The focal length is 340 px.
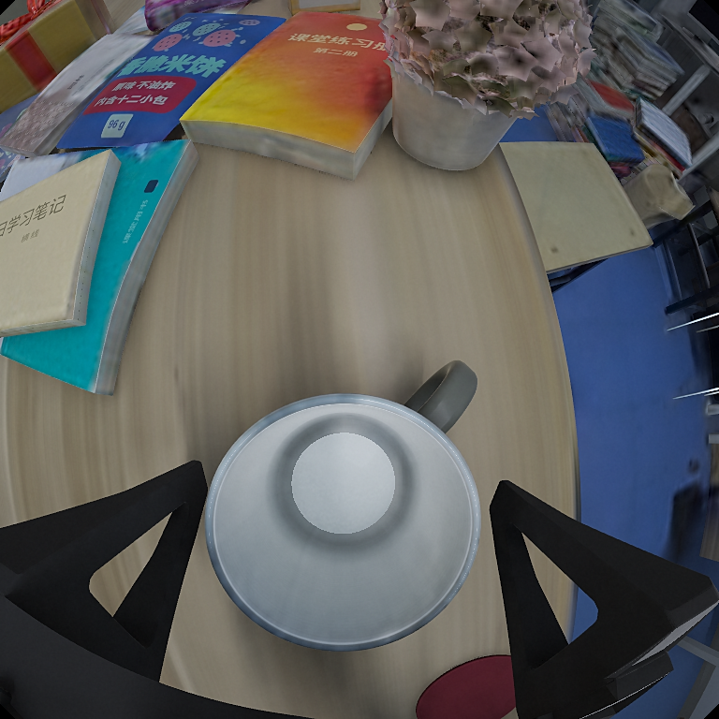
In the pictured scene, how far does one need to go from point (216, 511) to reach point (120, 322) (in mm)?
164

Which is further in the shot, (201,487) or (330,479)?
(330,479)

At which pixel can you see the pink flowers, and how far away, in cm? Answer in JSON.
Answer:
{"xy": [501, 80], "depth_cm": 12.1}

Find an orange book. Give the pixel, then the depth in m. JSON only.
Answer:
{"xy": [304, 106], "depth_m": 0.197}

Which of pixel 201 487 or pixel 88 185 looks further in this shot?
pixel 88 185

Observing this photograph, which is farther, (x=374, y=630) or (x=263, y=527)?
(x=263, y=527)

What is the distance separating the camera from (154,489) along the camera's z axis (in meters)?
0.073

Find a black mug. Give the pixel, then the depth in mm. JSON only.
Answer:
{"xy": [389, 540], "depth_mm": 151}

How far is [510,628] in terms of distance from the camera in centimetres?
7.4

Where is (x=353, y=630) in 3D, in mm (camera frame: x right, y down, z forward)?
(-2, 86, 85)

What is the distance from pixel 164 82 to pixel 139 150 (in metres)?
0.084

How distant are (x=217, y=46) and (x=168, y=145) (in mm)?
143

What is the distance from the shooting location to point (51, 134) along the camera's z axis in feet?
0.655

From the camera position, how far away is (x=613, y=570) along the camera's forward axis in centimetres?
4.5

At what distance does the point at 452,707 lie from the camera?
6.01 inches

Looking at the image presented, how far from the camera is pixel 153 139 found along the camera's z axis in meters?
0.202

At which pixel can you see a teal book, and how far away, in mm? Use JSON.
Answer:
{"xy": [111, 316], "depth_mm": 173}

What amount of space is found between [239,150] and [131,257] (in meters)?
0.118

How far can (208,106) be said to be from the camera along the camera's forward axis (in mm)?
198

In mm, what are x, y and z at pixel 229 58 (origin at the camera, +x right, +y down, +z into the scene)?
(-122, -284, 219)

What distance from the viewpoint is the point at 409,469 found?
0.539 feet
